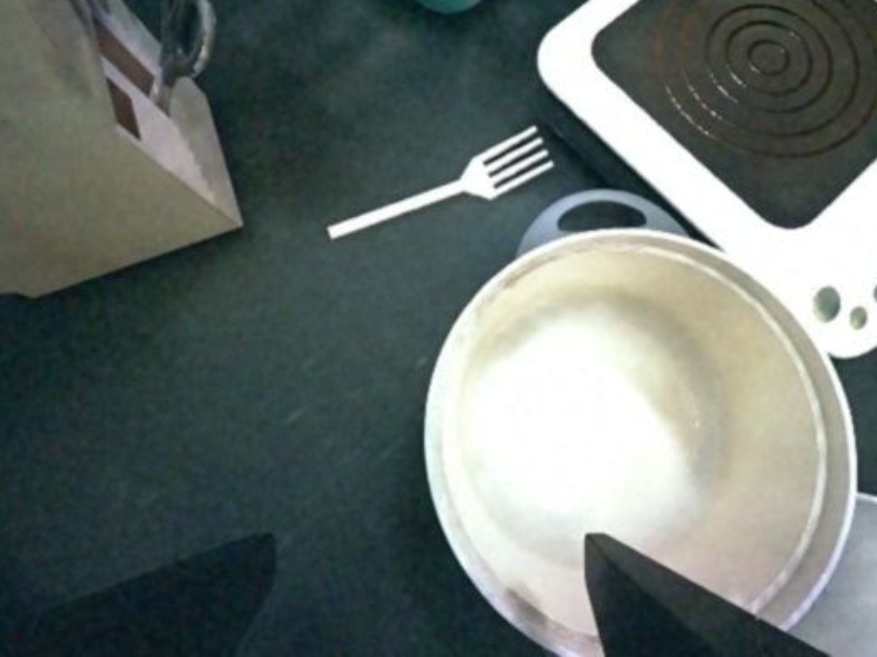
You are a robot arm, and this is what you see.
<question>Which direction and how far sideways to align the fingertips with the toy fork?</question>
<answer>Right by 0.005 metres.</answer>
<question>Looking at the gripper, is point (358, 149) off to its left or its right?
A) left
B) right</question>
<answer>A</answer>
<question>What is the two-direction offset between the gripper axis and point (308, 243)?
A) right by 0.071 metres, down by 0.090 metres
B) left by 0.071 metres, up by 0.090 metres
C) left by 0.071 metres, down by 0.090 metres
D) right by 0.071 metres, up by 0.090 metres</question>
<answer>B</answer>
<question>If the gripper were to line up with point (637, 301), would it shift left or right?
A) left
B) right</question>
<answer>B</answer>
<question>Approach-axis distance from fingertips to the toy fork, please.
A) 0.093 metres
B) 0.044 metres
C) 0.010 metres
D) 0.021 metres</question>
<answer>A</answer>
<question>In the hand cam, gripper up or down to aim squarely at the toy fork?
A) down
B) up</question>
<answer>B</answer>
